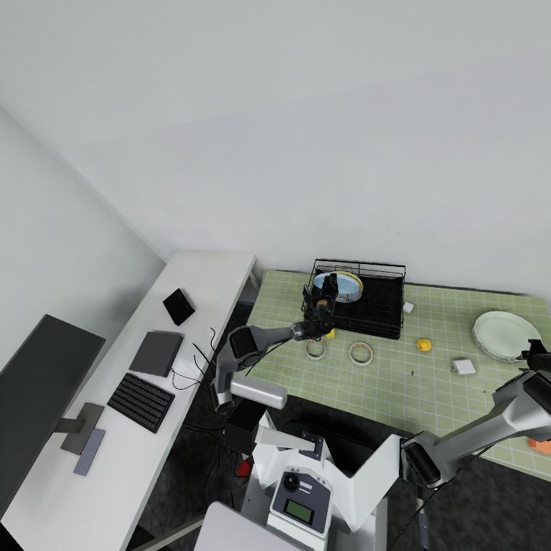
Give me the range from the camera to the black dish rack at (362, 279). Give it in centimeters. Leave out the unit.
116.9
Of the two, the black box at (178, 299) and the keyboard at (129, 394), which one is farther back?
black box
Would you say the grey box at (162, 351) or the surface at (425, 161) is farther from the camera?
grey box at (162, 351)
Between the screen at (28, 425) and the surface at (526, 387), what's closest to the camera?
surface at (526, 387)
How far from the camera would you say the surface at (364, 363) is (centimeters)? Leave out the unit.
94.3
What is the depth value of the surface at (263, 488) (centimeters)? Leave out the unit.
79.0
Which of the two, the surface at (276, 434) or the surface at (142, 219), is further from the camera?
surface at (142, 219)
